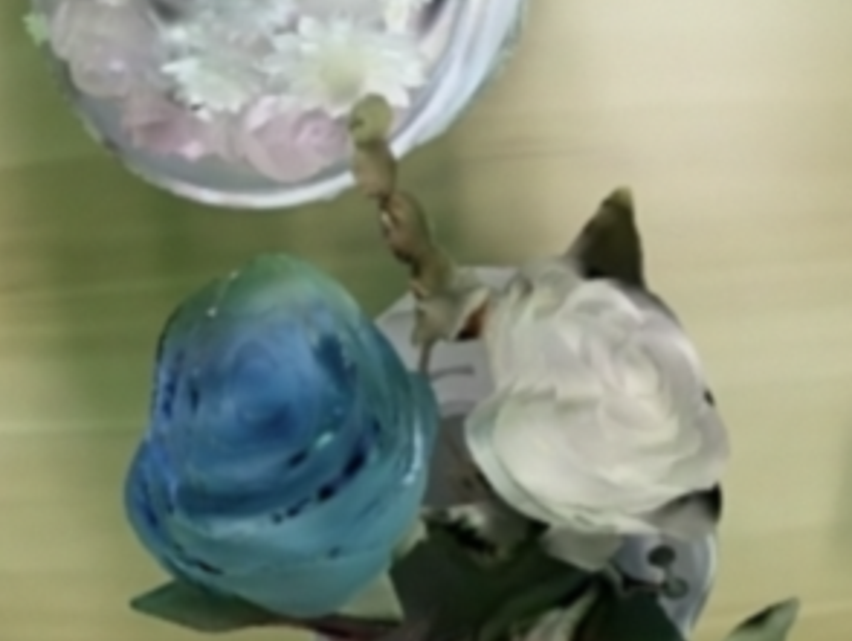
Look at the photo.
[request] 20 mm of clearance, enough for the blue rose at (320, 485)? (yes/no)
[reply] no
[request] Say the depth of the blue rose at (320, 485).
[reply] Close to 10.1 cm.
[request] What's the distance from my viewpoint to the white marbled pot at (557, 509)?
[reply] Roughly 12.8 cm from the viewpoint.
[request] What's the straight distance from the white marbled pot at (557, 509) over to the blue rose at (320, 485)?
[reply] My estimate is 4.0 cm.
